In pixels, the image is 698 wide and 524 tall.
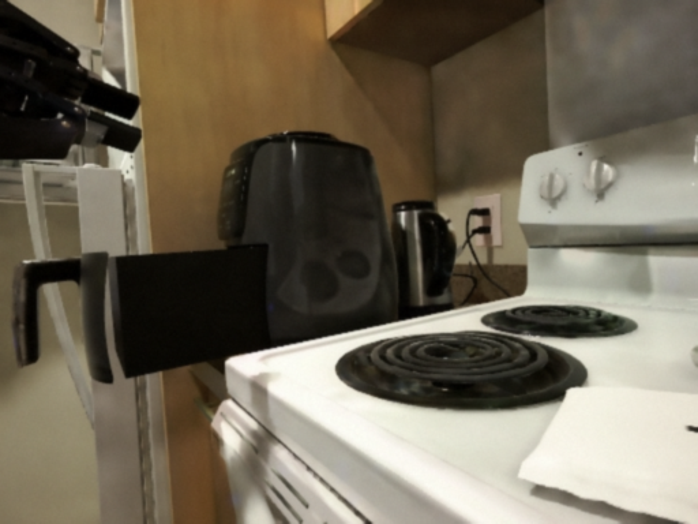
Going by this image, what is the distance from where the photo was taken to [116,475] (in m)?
0.687

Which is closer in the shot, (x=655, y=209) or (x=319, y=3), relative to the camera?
(x=655, y=209)

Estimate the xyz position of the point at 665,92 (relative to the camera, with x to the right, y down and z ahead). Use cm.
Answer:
(50.5, -27.1, 64.8)

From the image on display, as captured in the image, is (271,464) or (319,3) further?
(319,3)

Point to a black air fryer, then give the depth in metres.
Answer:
(333,223), 0.576 metres

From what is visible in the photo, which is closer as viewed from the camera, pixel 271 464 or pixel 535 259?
pixel 271 464

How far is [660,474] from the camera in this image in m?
0.173

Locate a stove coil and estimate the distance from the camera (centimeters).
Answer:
(438, 370), 34.7 centimeters

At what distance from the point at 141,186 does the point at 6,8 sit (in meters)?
0.441

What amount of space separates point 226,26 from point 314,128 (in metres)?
0.243

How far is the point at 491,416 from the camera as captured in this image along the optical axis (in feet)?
0.923

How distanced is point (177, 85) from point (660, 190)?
0.778 metres

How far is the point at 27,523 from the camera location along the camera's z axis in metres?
1.275

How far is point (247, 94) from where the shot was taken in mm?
782

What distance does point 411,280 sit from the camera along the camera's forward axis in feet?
2.527

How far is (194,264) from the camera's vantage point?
50.6 centimetres

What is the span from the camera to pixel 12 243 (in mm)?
1249

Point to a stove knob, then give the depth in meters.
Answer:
(597, 183), 0.625 meters

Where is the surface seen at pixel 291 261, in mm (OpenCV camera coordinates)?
(-78, -1, 550)

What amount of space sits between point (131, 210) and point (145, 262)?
287 millimetres
